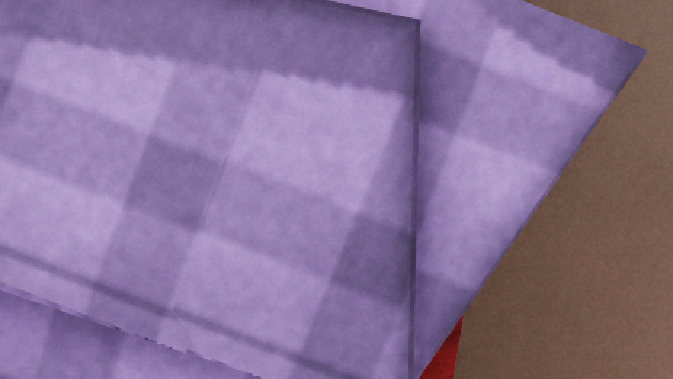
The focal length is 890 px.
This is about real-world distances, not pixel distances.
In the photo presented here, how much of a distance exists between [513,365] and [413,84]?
125 mm

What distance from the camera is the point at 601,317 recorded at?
252 millimetres

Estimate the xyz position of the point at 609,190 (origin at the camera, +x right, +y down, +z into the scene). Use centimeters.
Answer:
(7.8, 0.0, 24.9)

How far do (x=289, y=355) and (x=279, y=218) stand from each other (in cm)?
2.5

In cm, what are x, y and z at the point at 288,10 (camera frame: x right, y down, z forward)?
(-0.8, -3.2, 15.8)

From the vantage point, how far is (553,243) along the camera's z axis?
0.251m

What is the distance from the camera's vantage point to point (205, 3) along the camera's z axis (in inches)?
6.24

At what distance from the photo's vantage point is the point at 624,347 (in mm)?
253

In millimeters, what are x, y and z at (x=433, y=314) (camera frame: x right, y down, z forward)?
(19, 24, 167)

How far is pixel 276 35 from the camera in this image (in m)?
0.158

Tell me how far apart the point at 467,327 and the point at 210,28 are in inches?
5.22

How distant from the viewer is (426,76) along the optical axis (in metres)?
0.163

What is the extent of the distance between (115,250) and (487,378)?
0.134 meters

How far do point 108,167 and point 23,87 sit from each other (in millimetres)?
21

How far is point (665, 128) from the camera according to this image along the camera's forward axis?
0.808 feet

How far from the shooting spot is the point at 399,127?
0.524ft

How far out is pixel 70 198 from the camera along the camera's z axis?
0.531ft
